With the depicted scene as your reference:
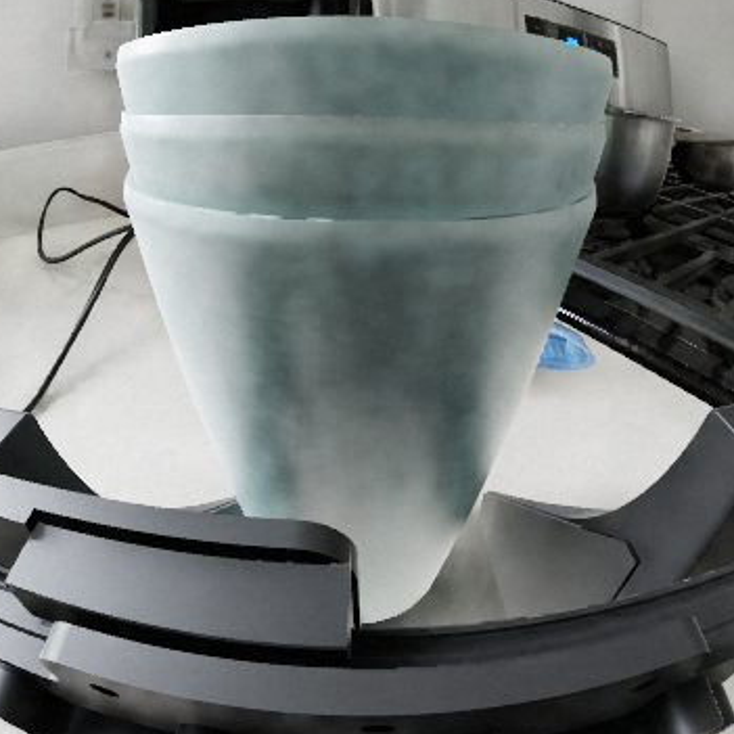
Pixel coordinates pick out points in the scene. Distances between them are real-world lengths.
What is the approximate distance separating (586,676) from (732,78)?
114.8 cm

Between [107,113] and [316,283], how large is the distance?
1.789ft

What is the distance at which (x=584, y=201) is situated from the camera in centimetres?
6.2

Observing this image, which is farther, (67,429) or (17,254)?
(17,254)

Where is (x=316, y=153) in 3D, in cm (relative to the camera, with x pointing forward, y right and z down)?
(4.5, -0.5, -2.2)

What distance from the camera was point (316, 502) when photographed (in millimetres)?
87

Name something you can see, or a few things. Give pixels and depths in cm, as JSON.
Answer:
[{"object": "pale blue-green cup", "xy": [390, 419], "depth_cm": 7.0}]

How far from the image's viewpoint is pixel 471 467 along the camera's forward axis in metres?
0.090

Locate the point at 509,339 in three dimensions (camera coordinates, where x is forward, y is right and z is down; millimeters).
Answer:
(68, 21, -4)

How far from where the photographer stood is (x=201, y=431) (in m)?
0.209

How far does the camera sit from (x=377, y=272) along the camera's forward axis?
0.053 m

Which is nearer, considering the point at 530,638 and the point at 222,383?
the point at 530,638

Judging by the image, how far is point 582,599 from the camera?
0.082 meters

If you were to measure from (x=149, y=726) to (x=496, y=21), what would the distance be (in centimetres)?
65.0

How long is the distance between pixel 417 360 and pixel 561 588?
0.067 meters

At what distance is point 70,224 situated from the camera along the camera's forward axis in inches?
17.57

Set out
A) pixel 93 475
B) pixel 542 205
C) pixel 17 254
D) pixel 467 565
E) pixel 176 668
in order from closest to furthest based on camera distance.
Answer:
pixel 176 668, pixel 542 205, pixel 467 565, pixel 93 475, pixel 17 254

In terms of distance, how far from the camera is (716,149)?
0.519 m
